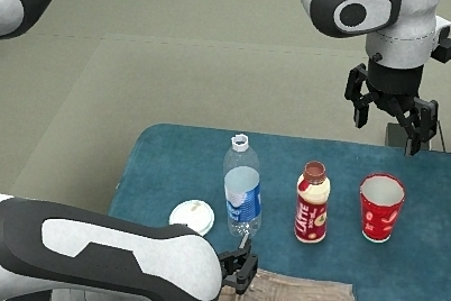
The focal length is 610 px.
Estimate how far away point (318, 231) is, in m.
1.065
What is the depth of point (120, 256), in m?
0.514
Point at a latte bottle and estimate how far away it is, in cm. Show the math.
Pixel: (313, 179)
Edges: (297, 201), (326, 203)
Apparent size = sqrt((326 - 297)**2 + (203 - 201)**2) = 29 px
Physical size ~ 4.9 cm
Depth = focal length * physical size / apparent size = 610 * 4.9 / 29 = 103.1 cm
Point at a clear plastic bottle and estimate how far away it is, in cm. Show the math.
Pixel: (240, 185)
Edges: (224, 187), (260, 185)
Apparent size = sqrt((260 - 224)**2 + (187 - 185)**2) = 36 px
Physical size ~ 6.0 cm
Depth = focal length * physical size / apparent size = 610 * 6.0 / 36 = 101.7 cm
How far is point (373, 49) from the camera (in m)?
0.804
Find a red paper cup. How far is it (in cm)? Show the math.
Pixel: (386, 188)
Edges: (382, 174), (382, 242)
Apparent size = 242 - 174 = 68 px
Physical size ~ 12.2 cm
Depth = focal length * physical size / apparent size = 610 * 12.2 / 68 = 109.4 cm
